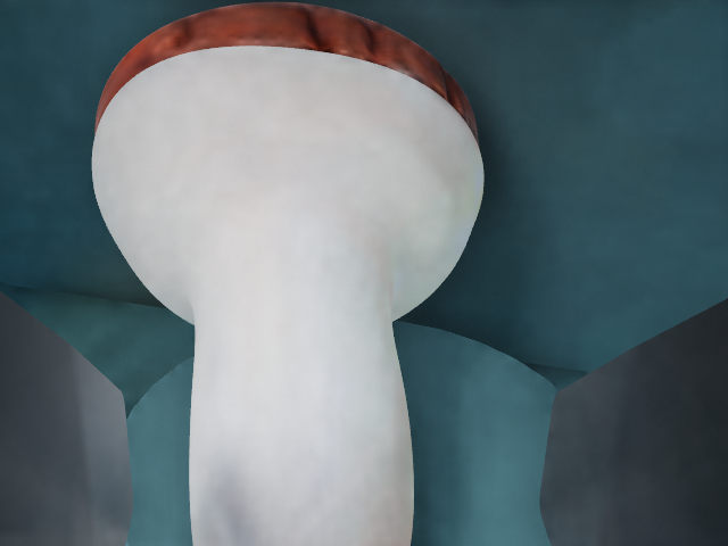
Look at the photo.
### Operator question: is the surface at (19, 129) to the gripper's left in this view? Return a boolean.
true

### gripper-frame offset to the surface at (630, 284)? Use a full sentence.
The fingertips will meet the surface at (630, 284) after a gripper-frame move of 4.5cm right, 1.6cm down and 6.0cm forward.

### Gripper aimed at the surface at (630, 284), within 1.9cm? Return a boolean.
false

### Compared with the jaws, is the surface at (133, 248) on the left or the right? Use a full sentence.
With respect to the fingers, the surface at (133, 248) is located on the left.

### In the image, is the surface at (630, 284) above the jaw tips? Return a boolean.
True.

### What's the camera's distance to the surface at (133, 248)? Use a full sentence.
Seen from the camera, the surface at (133, 248) lies at a depth of 11.6cm.

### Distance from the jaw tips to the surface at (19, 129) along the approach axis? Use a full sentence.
Depth-wise, along the approach, the surface at (19, 129) lies in front of the fingers by 8.5cm.

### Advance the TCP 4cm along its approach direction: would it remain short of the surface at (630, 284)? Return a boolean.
true

